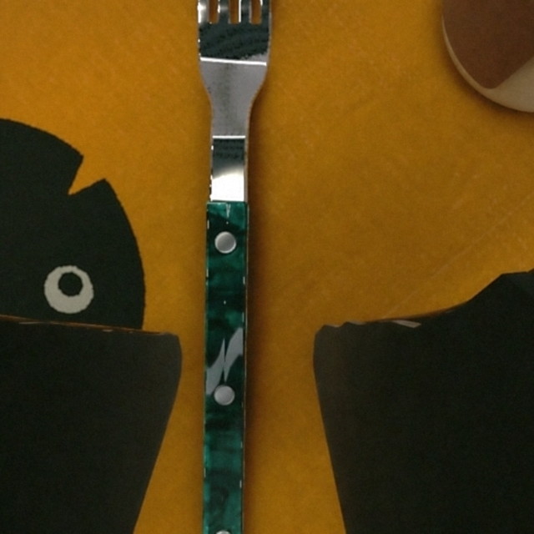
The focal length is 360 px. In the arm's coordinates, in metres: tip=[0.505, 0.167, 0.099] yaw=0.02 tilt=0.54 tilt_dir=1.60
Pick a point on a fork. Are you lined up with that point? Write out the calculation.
Fork: pixel (234, 60)
Going straight down, the gripper lands at: (250, 312)
Error right in the picture ≈ -0.005 m
Error up in the picture ≈ 0.084 m
Picture right, in the arm's axes = (cos(yaw), sin(yaw)) = (cos(0.02), sin(0.02)) = (1.000, 0.020)
Picture up, in the arm's axes = (-sin(yaw), cos(yaw)) = (-0.020, 1.000)
Move = error right × picture right + error up × picture up = -0.005 × (1.000, 0.020) + 0.084 × (-0.020, 1.000) = (-0.007, 0.084) m
Goal = tip + move = (0.505, 0.167) + (-0.007, 0.084) = (0.498, 0.251) m
Length of the move = √((-0.007)² + 0.084²) = 0.084 m
Lined up (within 0.02 m)? 0.084 ≥ 0.02, so no
